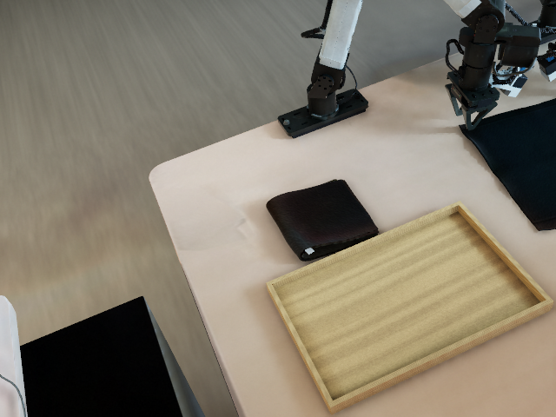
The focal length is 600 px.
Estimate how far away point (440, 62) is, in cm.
143.9
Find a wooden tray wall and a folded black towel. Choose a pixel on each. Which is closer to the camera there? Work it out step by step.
Wooden tray wall: at (405, 373), depth ~ 88.9 cm
Folded black towel: at (324, 216), depth ~ 112.0 cm
Compare the depths: 88.9 < 112.0
Closer to the camera: wooden tray wall
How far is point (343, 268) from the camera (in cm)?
105.2
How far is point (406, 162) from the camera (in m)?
1.221
